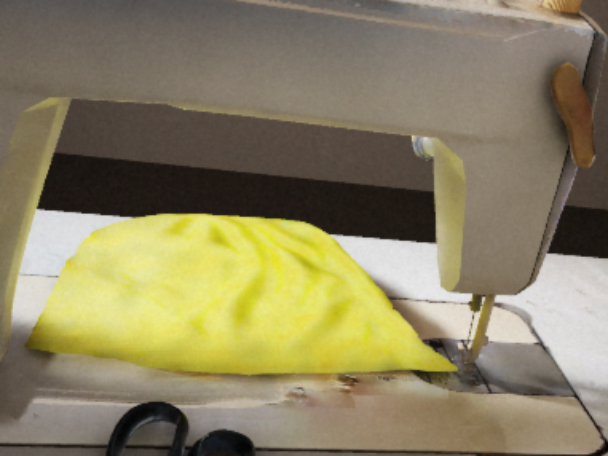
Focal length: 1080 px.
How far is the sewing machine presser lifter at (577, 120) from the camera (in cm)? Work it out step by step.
True size ≈ 5.4 cm
Opposite edges: (559, 65), (591, 163)
Apparent size = √((591 - 559)² + (163 - 65)²) = 103 px
Distance from the camera = focal length · true size / apparent size = 1080 · 5.4 / 103 = 56.6 cm
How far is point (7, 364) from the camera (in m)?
0.576
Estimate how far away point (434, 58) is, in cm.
53.1
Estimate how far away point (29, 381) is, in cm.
56.6
